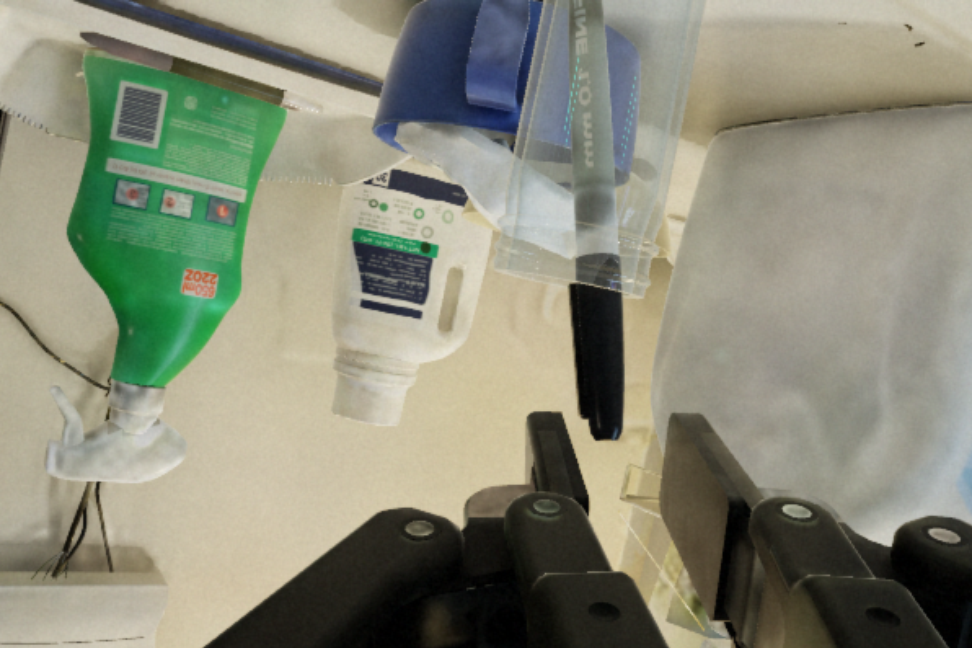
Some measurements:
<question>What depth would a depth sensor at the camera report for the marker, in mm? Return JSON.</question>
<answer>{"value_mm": 220}</answer>
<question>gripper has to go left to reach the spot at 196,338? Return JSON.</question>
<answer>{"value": true}</answer>
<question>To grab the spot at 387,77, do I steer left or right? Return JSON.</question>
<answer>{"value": "left"}</answer>
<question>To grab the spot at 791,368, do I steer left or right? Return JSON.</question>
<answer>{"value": "right"}</answer>
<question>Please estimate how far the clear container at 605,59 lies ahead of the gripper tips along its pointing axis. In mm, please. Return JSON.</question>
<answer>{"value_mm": 77}</answer>
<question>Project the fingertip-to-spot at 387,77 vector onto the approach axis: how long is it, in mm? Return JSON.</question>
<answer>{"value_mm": 199}</answer>
